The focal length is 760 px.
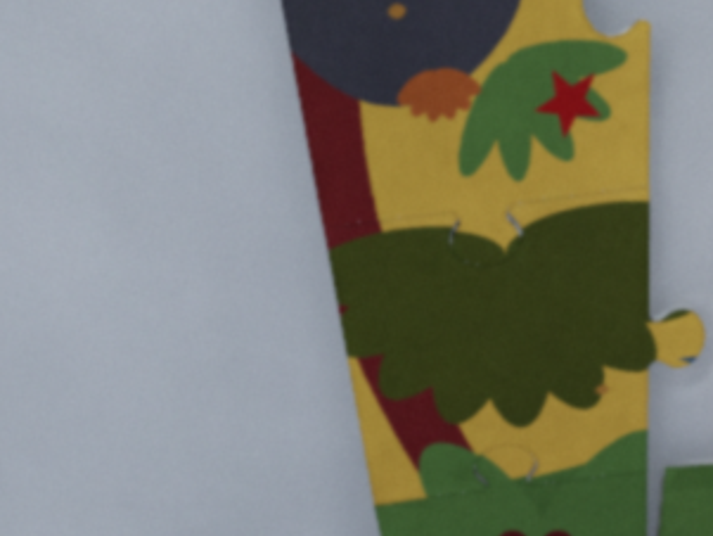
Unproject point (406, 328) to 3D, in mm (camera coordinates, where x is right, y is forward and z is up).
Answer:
(9, 133, -11)

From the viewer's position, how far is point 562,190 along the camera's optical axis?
122 mm

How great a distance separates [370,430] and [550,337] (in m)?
0.038

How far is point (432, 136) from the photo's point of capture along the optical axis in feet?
0.398

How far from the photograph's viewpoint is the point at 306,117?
0.122 m

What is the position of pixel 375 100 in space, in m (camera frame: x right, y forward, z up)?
(0.003, 0.120, 0.025)

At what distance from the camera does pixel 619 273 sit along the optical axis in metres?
0.126

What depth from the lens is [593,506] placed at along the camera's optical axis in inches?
5.61

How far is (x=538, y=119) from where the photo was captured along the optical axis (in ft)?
0.390

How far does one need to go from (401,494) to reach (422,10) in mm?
87

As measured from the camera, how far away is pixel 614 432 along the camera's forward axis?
5.37 inches

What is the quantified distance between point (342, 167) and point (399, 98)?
0.014 meters

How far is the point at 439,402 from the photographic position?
5.42 inches

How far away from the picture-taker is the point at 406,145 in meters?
0.122

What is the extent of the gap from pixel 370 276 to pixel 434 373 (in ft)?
0.071

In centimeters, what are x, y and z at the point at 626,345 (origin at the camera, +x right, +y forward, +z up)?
(4.8, 13.0, -1.4)

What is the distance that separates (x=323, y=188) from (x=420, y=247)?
0.018m
